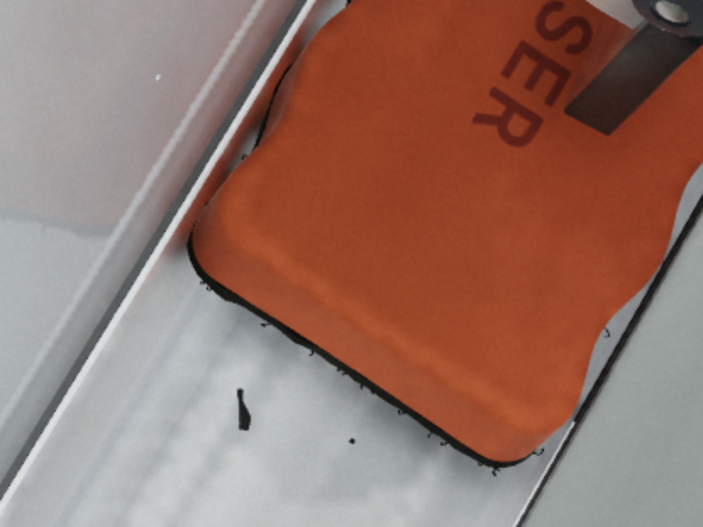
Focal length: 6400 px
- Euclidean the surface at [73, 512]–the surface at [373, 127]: 6.6 centimeters.
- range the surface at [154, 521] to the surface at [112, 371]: 2.8 centimeters.
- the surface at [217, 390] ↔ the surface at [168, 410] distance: 0.9 centimeters.
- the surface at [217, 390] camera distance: 87.8 centimeters.
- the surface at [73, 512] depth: 86.0 centimeters.
